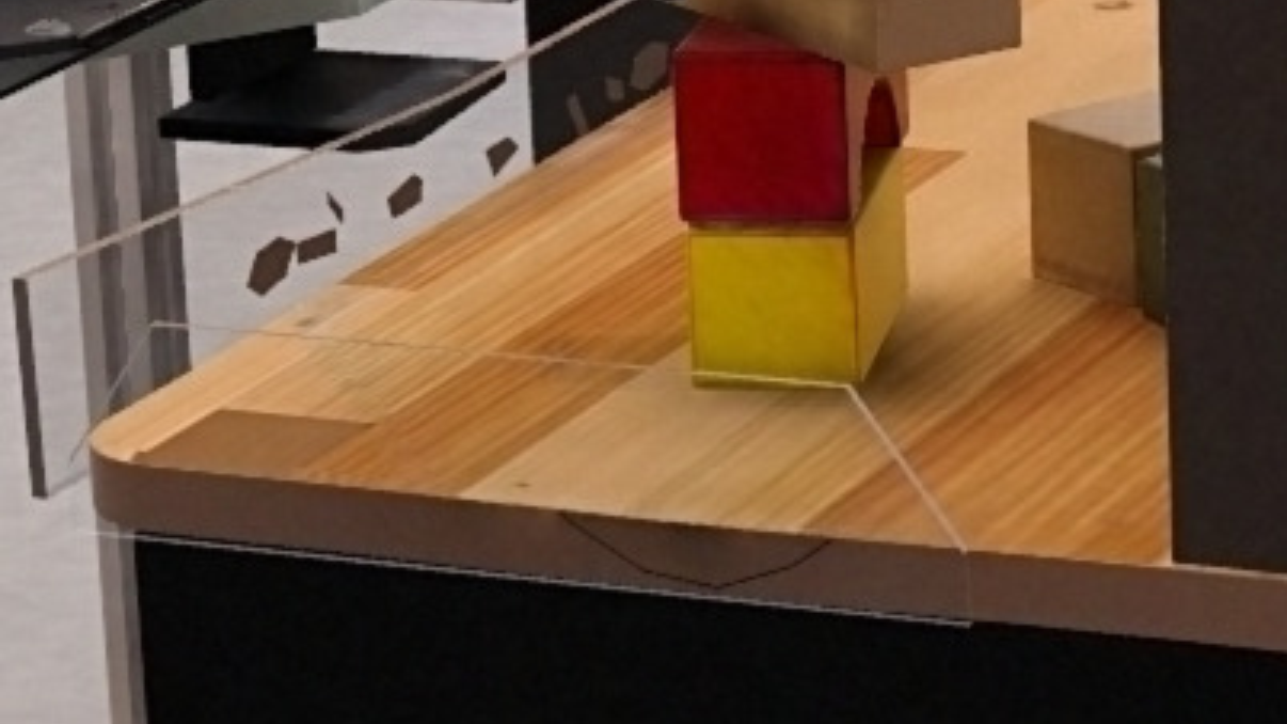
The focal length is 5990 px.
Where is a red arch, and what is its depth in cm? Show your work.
Location: (760, 113)
Edge pixels: (790, 44), (790, 223)
Apparent span = 223 − 44 = 179 px
Physical span ≈ 3.1 cm
Depth = focal length × physical span ÷ apparent span = 5990 × 3.1 ÷ 179 = 103.7 cm
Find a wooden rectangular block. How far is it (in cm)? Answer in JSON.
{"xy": [882, 24], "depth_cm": 98.3}
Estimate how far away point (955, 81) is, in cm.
122.2
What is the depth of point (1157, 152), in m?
1.055
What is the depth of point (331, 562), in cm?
98.4
